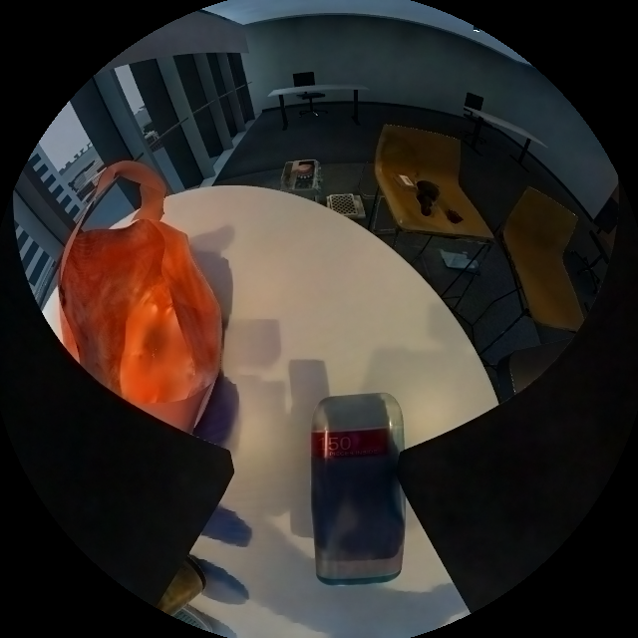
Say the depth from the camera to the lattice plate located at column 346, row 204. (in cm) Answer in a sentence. From the viewpoint of this photo, the lattice plate located at column 346, row 204 is 174.8 cm away.
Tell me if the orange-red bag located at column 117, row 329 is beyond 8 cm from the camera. yes
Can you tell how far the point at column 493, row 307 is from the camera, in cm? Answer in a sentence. The estimated depth of the point at column 493, row 307 from the camera is 130.0 cm.
